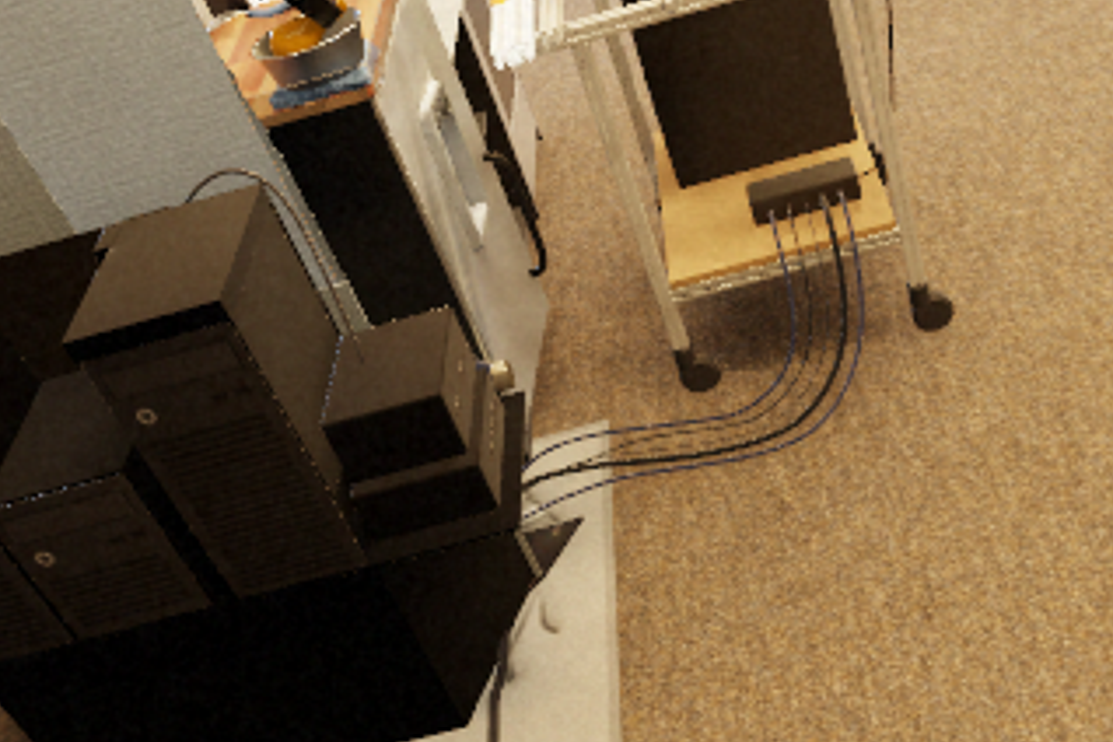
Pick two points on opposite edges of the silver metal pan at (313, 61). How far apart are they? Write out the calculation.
Actual size ≈ 10.5 cm
Opposite edges: (261, 62), (363, 34)
Size in the image = √((363 − 261)² + (62 − 34)²) = 106 px
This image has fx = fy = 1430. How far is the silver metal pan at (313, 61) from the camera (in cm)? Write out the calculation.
Distance = focal length × actual size / size in the image = 1430 × 10.5 / 106 = 141.7 cm
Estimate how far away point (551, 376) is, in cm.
197.1
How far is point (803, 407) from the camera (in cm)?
177.6
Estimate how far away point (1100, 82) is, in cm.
222.4
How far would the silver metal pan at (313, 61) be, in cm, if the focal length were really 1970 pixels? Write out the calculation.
Distance = focal length × actual size / size in the image = 1970 × 10.5 / 106 = 195.1 cm
